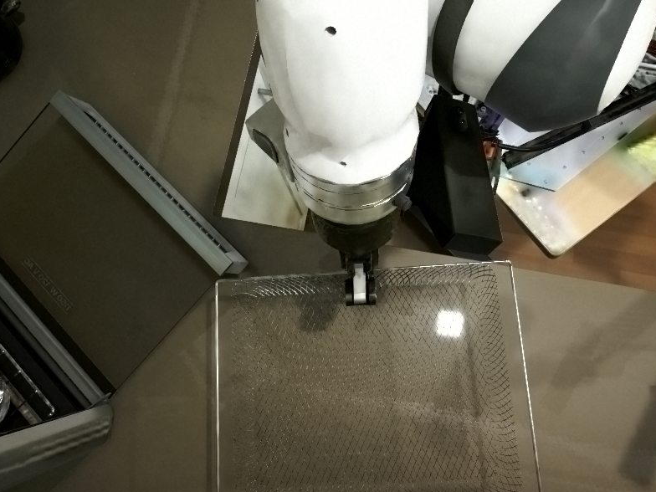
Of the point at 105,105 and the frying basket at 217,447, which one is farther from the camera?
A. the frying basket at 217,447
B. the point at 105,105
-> B. the point at 105,105
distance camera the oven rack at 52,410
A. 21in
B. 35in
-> A. 21in
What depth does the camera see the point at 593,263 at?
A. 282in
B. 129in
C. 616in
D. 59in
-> D. 59in
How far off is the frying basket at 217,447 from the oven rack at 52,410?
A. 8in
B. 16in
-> A. 8in
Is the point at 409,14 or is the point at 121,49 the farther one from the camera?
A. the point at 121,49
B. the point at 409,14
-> A. the point at 121,49
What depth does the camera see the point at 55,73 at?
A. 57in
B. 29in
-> B. 29in
